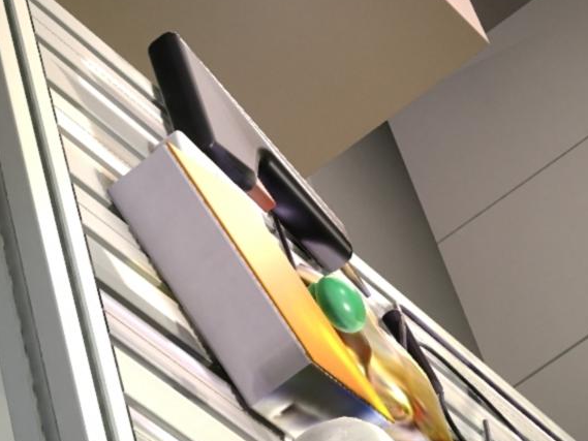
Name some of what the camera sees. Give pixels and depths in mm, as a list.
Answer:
- orange grey box (242,302): 1421 mm

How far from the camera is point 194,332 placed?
4.703 ft

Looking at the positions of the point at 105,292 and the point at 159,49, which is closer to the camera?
the point at 105,292

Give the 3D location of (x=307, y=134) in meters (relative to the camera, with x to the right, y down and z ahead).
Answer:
(0.017, -0.106, 3.028)

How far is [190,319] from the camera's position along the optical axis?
144.0 centimetres

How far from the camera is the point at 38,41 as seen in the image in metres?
1.524

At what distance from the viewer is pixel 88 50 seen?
5.183 feet

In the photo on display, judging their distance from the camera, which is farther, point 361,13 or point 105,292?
point 361,13

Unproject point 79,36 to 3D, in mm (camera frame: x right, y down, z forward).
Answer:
(-139, -119, 1584)

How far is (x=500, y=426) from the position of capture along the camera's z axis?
72.77 inches

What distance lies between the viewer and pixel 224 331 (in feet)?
4.674

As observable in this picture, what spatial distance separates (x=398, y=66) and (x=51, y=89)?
153.7 centimetres

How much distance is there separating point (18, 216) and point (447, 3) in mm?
1641

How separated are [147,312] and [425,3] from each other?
62.57 inches

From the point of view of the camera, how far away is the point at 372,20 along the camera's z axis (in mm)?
2928

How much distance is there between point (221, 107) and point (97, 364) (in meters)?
0.388

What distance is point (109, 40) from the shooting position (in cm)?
285.8

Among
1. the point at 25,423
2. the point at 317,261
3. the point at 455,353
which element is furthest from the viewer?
the point at 455,353
